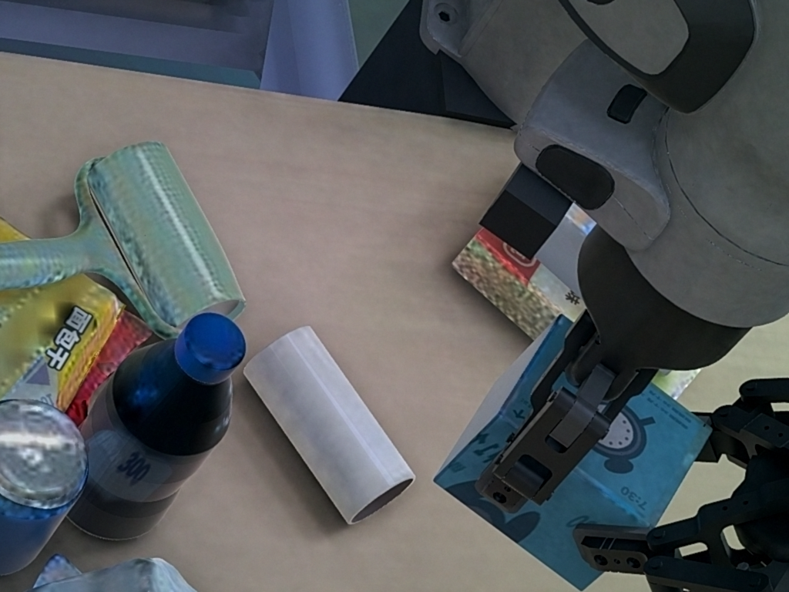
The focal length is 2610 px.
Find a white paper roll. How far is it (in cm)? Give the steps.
Pixel: (308, 395)
Edge pixels: (272, 342), (385, 505)
Span in the image = sqrt((385 - 272)**2 + (505 - 342)**2) = 198 px
Physical span ~ 10.9 cm
Depth = focal length * physical span / span in the image = 2610 * 10.9 / 198 = 143.7 cm
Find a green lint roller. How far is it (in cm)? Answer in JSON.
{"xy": [168, 220], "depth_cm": 138.6}
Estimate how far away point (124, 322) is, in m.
1.366
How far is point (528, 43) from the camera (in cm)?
155.4
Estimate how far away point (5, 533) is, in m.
1.239
